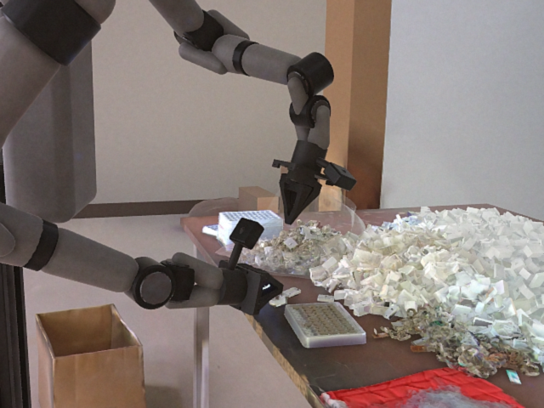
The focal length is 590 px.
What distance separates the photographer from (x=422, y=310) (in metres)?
0.929

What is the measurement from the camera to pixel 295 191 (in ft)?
3.453

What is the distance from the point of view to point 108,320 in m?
2.089

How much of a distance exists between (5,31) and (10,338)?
1.611 ft

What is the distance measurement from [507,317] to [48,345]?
1331 millimetres

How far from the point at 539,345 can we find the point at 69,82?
75.0 cm

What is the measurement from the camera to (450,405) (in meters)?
0.688

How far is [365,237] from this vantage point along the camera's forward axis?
3.821 feet

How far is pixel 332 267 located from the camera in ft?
3.614

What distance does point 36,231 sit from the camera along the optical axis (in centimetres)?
71.9

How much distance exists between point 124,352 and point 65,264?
1128 mm

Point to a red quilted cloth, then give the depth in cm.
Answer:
(390, 399), 71.1 cm

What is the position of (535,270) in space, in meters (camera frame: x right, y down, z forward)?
(0.423, 0.107, 0.946)

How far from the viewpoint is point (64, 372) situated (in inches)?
66.15

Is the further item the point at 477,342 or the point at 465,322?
the point at 465,322

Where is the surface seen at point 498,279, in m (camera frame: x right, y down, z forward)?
(0.370, 0.123, 0.964)

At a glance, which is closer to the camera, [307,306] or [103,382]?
[307,306]

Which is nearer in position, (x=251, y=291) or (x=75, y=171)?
(x=75, y=171)
